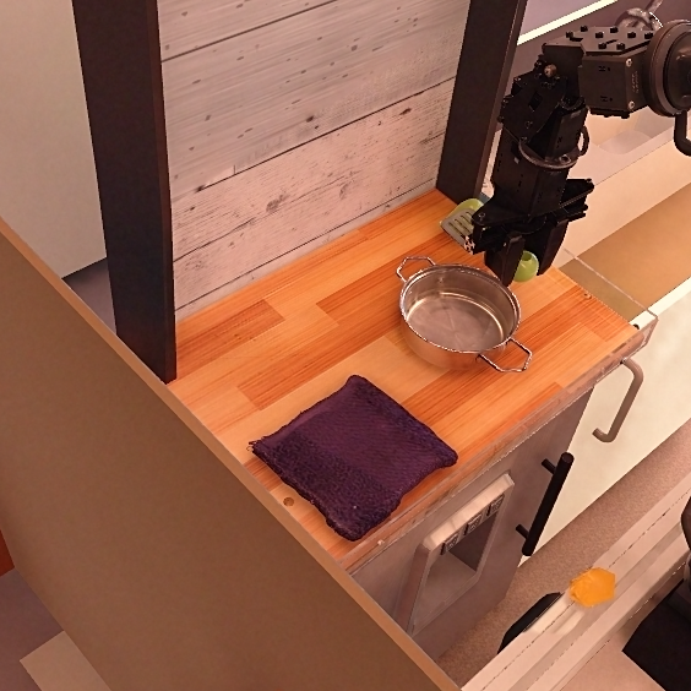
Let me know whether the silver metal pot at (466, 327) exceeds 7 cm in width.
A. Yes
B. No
A
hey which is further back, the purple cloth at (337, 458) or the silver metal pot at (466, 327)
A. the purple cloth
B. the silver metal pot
B
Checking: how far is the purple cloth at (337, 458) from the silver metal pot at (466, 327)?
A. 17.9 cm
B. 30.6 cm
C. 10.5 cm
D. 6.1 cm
A
